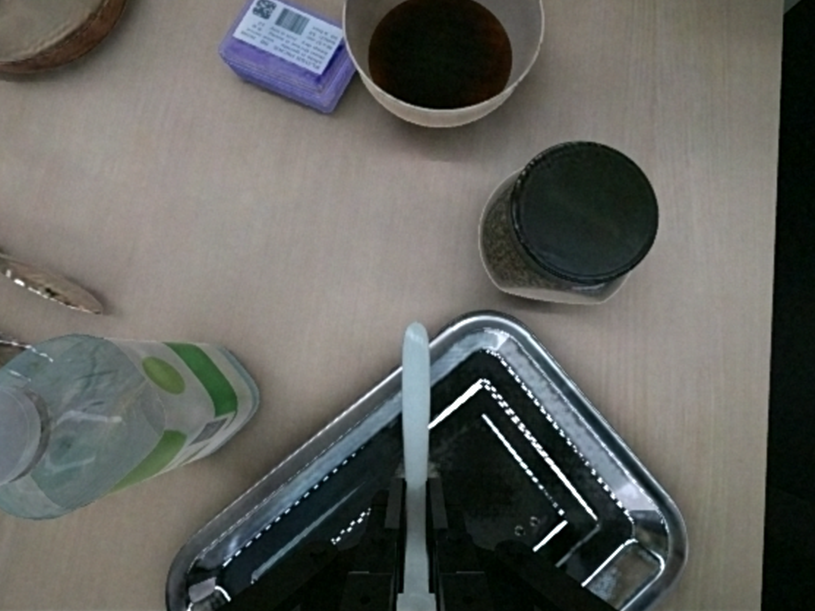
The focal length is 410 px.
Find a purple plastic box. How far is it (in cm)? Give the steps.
Location: (302, 66)
Edge pixels: (232, 24), (350, 76)
Span in the image = √((350 − 232)² + (76 − 24)²) = 129 px
Physical span ≈ 8.2 cm
Distance from the camera = focal length × physical span ÷ span in the image = 410 × 8.2 ÷ 129 = 26.1 cm
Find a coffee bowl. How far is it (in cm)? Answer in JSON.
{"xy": [466, 18], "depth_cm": 27.9}
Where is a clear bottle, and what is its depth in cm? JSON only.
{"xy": [141, 389], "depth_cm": 16.6}
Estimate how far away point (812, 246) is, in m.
0.785
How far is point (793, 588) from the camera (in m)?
0.334
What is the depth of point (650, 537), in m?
0.239
